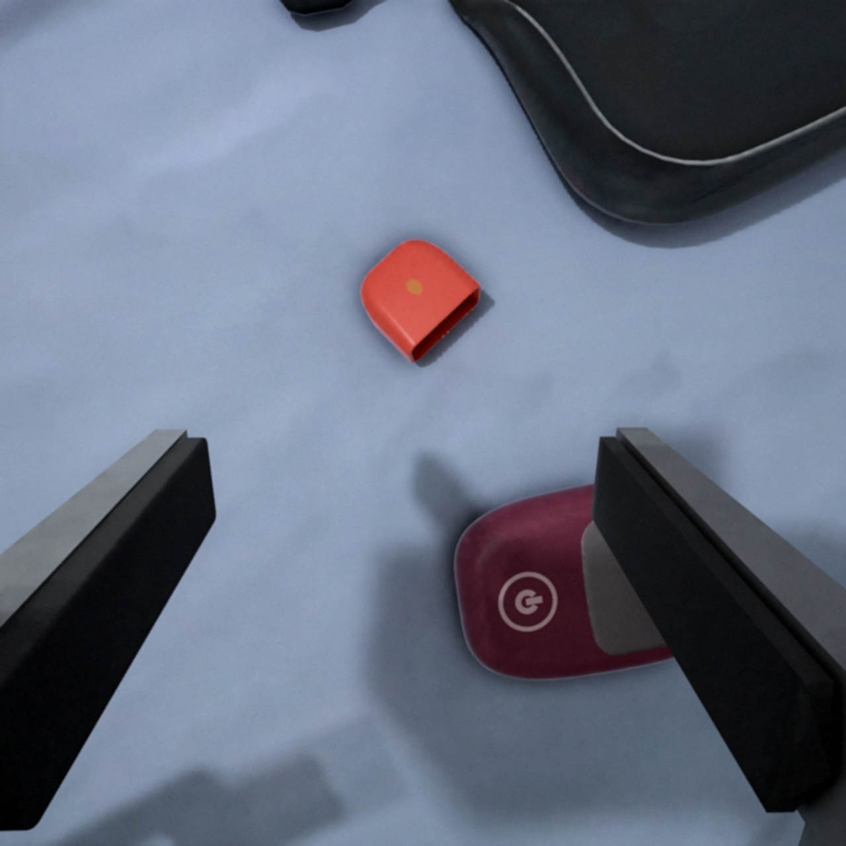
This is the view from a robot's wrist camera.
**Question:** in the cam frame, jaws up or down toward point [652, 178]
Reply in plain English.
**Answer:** For the fingers to point right at point [652, 178], the wrist-cam view says move up.

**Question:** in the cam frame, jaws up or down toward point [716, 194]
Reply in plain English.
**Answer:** For the fingers to point right at point [716, 194], the wrist-cam view says move up.

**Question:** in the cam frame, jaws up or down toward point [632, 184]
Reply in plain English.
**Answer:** For the fingers to point right at point [632, 184], the wrist-cam view says move up.

